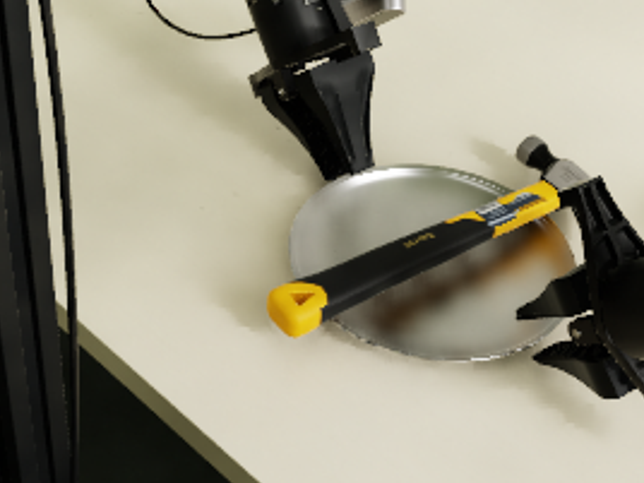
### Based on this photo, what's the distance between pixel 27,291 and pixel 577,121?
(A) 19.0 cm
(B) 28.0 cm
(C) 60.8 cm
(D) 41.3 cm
C

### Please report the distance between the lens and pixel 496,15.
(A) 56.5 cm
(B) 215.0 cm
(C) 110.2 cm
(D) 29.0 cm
C

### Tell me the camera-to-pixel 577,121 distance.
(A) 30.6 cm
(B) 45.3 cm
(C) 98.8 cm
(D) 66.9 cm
C

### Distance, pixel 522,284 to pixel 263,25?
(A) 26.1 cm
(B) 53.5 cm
A

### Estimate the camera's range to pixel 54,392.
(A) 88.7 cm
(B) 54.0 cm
B

